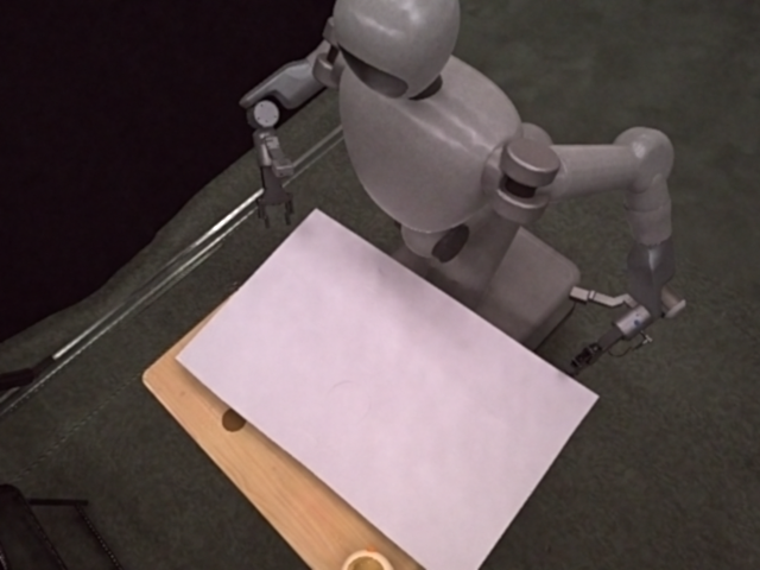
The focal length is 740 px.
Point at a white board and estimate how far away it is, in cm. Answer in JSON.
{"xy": [355, 362], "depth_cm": 163.6}
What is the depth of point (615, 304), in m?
1.599
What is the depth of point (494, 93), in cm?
130.4
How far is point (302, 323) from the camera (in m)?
1.687
